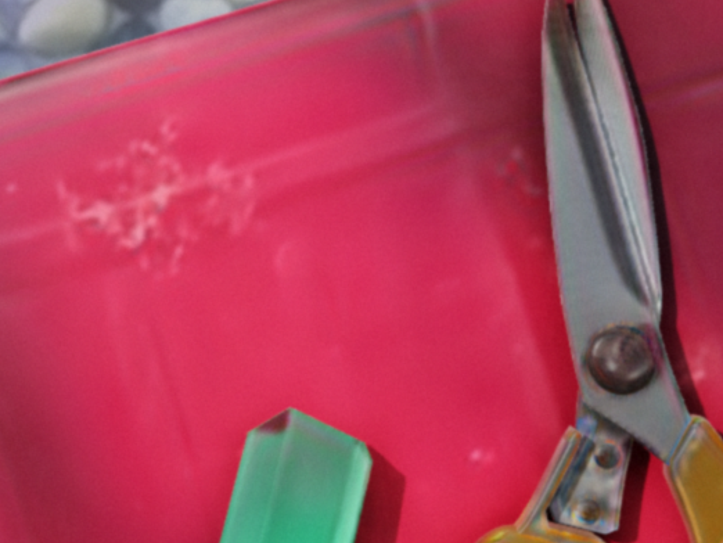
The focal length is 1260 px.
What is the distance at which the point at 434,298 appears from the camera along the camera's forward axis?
0.275 metres

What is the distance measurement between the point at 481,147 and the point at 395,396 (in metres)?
0.057

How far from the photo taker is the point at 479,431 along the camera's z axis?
27.5 centimetres

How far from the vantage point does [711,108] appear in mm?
274

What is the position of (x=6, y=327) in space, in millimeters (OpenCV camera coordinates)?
(-77, 12, 276)

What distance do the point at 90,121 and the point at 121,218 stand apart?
0.87 inches

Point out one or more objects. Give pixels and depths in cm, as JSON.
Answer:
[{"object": "scissors", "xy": [619, 352], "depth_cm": 26.4}, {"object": "long green strip", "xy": [270, 542], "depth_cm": 27.2}]

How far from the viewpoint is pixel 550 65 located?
26.8 cm

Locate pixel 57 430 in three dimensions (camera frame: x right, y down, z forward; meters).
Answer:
(-0.066, 0.034, 0.275)

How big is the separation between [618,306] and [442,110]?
0.187 ft

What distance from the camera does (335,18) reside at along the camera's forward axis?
275 mm

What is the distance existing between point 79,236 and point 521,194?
9.6 centimetres

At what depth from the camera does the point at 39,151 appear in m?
0.276

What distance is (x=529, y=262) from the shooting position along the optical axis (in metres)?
0.275

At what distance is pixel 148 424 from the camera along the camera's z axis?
27.5cm
